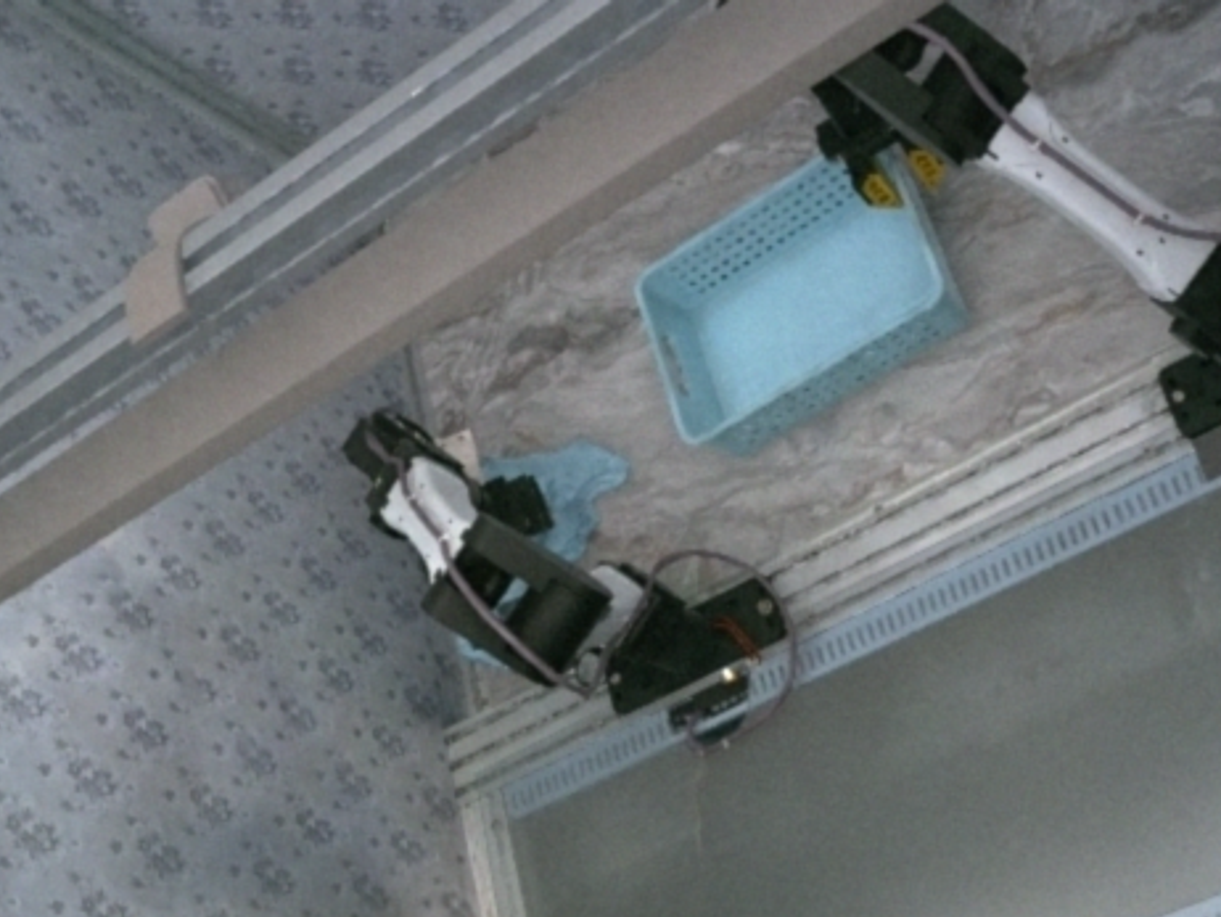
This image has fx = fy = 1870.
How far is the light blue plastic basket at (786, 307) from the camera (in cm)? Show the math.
Physical size ≈ 30.4 cm
Opposite edges: (660, 377), (929, 219)
Size in pixels = √((929 − 660)² + (377 − 219)²) = 312 px
Distance from the camera = focal length × physical size ÷ size in pixels = 1870 × 30.4 ÷ 312 = 182.2 cm
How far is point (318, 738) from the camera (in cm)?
179.8
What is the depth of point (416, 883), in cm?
183.3
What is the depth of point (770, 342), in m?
1.865
